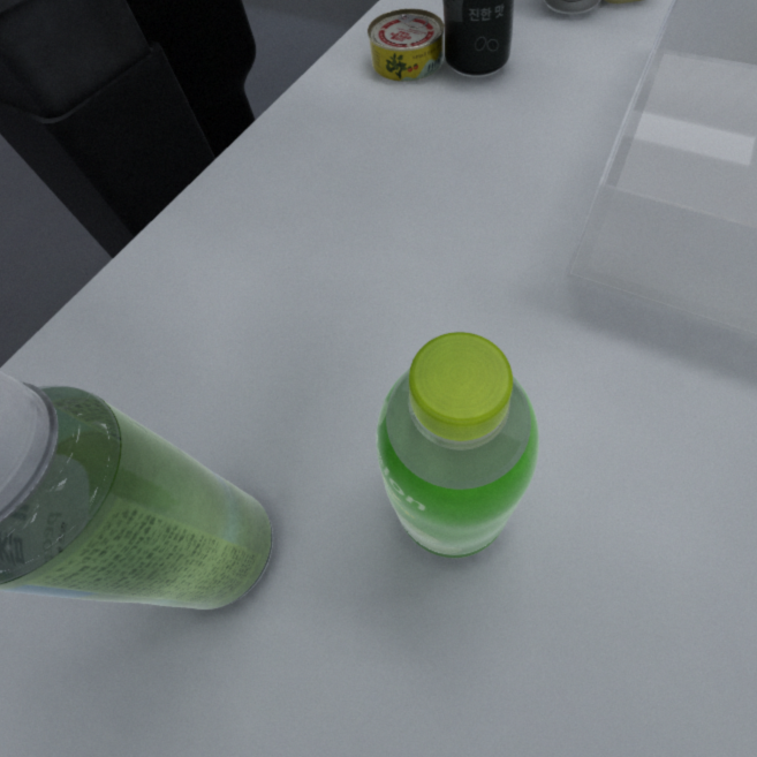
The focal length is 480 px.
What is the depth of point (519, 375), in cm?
30.1
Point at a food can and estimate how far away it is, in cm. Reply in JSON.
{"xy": [414, 40], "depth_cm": 46.4}
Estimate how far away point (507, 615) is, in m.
0.23
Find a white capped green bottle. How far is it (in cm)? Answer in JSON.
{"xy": [114, 537], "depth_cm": 13.5}
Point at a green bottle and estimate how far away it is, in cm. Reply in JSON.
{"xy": [463, 519], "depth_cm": 16.1}
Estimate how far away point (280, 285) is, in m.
0.35
